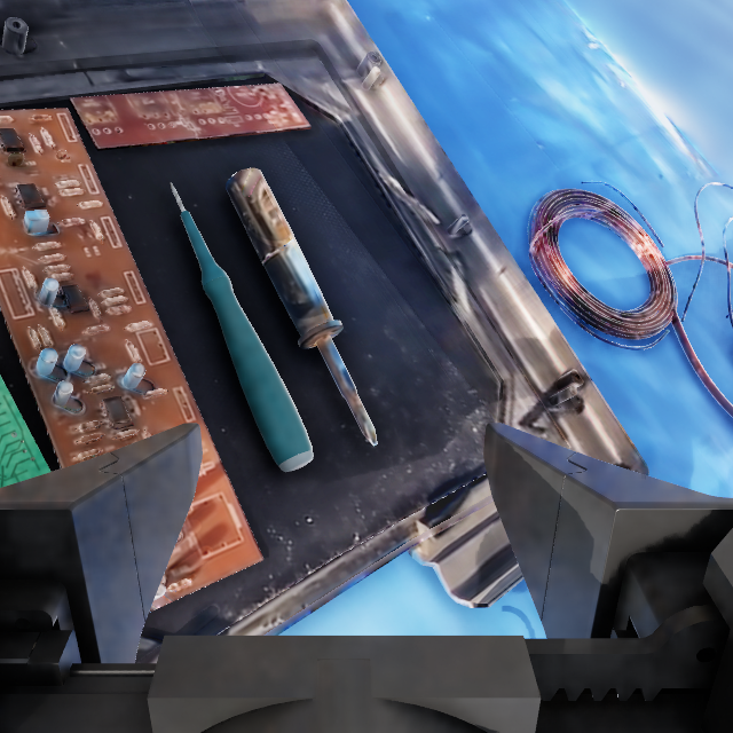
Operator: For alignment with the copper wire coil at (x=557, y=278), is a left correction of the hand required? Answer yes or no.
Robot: no
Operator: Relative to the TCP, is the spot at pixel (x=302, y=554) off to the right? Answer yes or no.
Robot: no
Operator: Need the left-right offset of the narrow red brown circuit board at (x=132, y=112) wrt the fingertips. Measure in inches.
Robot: Around 4 in left.
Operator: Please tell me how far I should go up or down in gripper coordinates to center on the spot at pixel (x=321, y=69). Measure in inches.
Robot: In the gripper frame, the vertical correction needed to align with the spot at pixel (x=321, y=69) is 3 in up.
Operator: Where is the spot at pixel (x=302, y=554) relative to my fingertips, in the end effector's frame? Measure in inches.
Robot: Move 1 in left, 3 in down and 2 in forward.
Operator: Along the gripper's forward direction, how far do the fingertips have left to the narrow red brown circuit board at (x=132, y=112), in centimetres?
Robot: 17 cm in the pointing direction.
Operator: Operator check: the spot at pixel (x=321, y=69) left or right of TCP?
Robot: My answer: left.
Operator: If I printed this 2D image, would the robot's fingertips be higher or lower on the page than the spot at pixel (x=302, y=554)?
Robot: The robot's fingertips are higher in the 2D image.
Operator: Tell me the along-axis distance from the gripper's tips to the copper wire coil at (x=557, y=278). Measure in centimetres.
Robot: Close to 22 cm.
